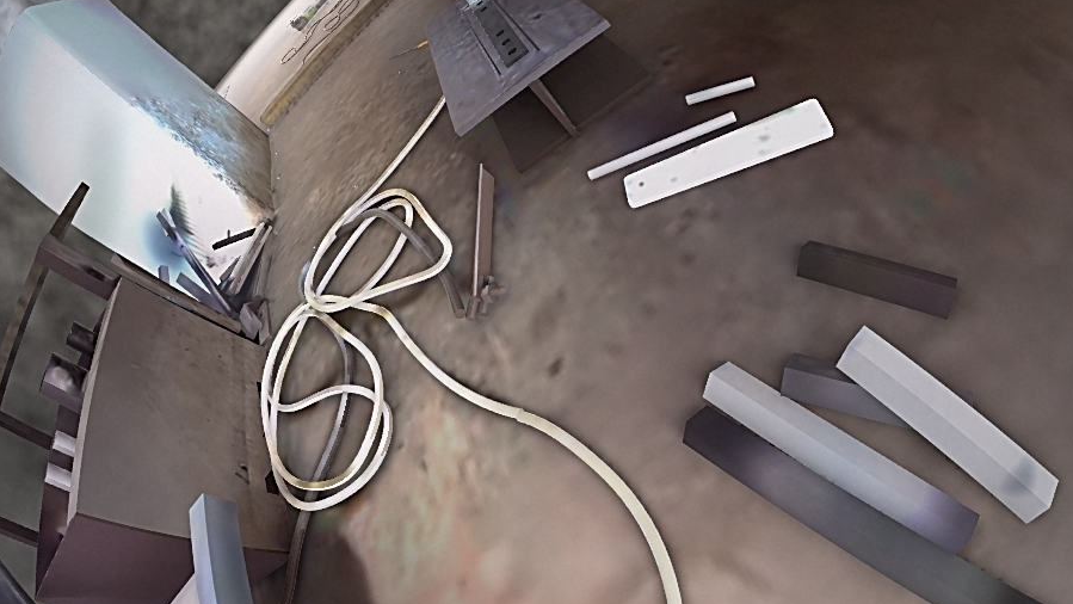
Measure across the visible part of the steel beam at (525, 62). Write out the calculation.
True size ≈ 19.7 cm
Endpoints: (451, 120), (593, 10)
Apparent size = sqrt((593 - 451)^2 + (120 - 10)^2) = 180 px
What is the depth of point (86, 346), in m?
0.541
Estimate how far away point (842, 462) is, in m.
0.245
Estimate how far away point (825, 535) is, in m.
0.234
